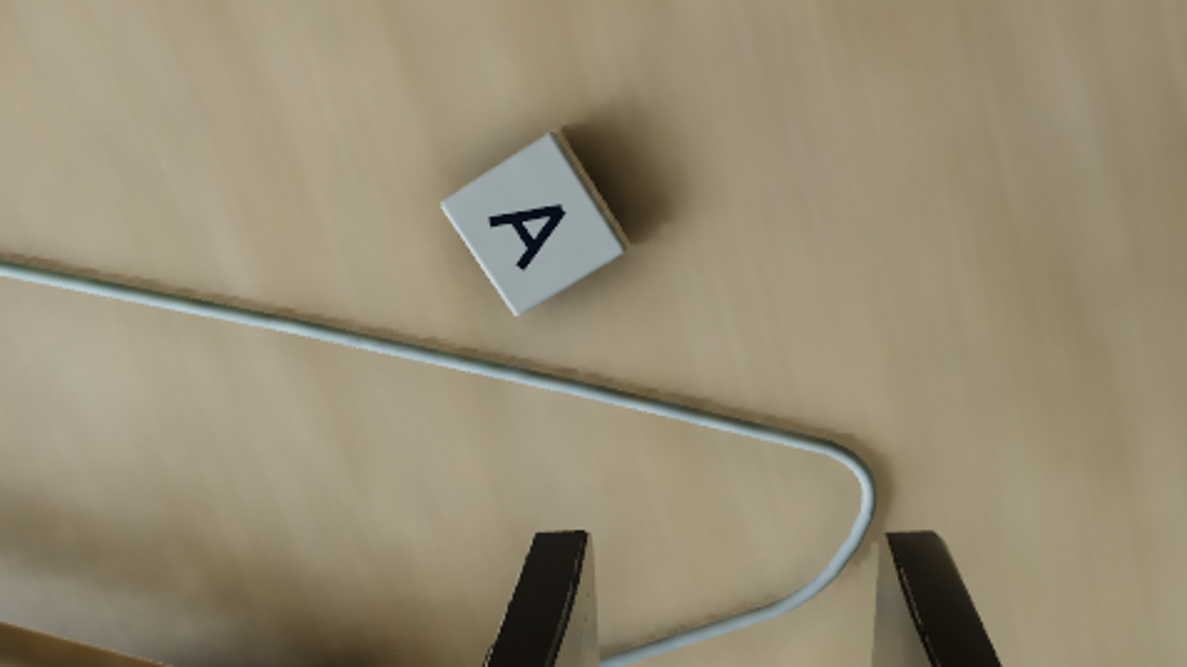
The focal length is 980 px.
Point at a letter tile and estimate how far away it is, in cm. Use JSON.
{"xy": [523, 217], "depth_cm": 13.5}
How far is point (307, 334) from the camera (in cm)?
14.5
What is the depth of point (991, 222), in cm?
14.1
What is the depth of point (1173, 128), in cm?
13.7
